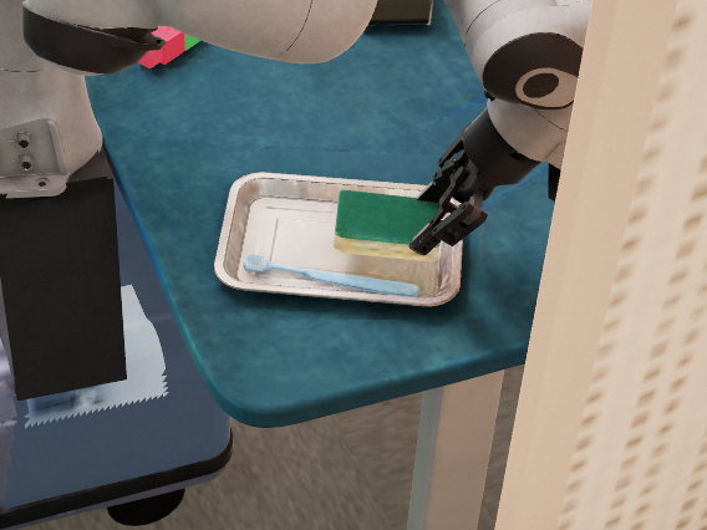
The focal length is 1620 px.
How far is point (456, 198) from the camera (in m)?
1.61
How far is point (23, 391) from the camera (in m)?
2.02
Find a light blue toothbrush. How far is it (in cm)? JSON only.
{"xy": [403, 288], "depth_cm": 167.6}
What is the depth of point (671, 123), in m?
0.76
